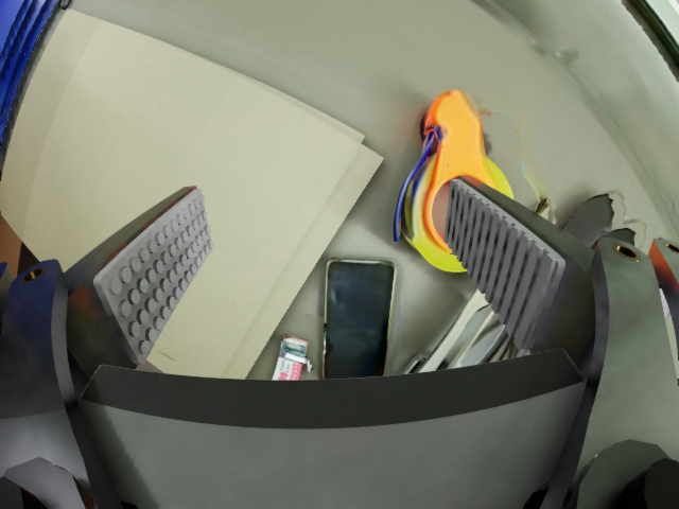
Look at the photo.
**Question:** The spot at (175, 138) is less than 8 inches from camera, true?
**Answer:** No

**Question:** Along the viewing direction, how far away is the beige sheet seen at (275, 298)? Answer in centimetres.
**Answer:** 34.3 centimetres

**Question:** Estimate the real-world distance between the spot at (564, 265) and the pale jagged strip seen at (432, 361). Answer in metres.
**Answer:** 0.301 metres

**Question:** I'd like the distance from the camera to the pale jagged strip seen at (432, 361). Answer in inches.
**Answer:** 12.4 inches

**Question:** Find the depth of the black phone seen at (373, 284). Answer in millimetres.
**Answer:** 333 millimetres

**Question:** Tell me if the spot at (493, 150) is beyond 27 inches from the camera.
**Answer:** No

